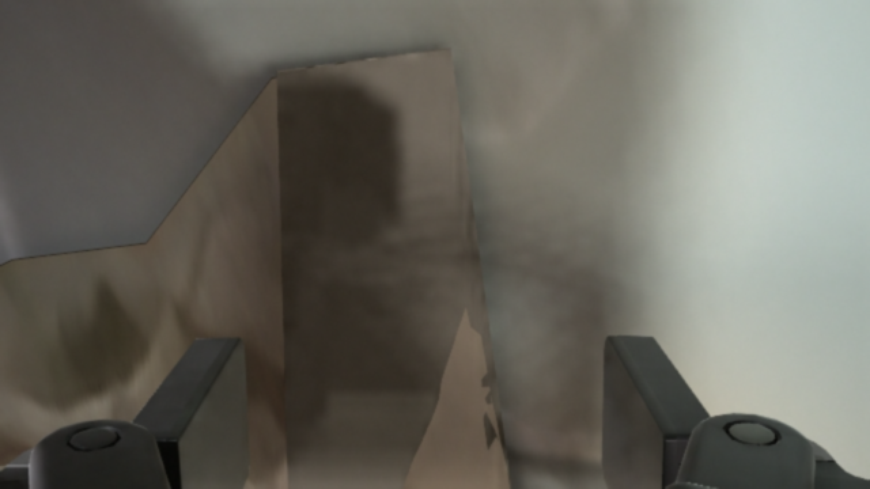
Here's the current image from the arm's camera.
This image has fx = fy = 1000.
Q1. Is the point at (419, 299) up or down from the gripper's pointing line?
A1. down

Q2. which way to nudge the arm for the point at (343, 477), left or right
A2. left

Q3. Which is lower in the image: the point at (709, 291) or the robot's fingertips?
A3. the robot's fingertips

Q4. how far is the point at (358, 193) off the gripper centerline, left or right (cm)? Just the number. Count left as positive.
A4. 1.8

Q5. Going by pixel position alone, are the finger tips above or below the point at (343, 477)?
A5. above

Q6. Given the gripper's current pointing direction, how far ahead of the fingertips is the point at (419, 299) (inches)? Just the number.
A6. 4.0

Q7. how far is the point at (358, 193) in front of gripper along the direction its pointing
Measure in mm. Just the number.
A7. 100

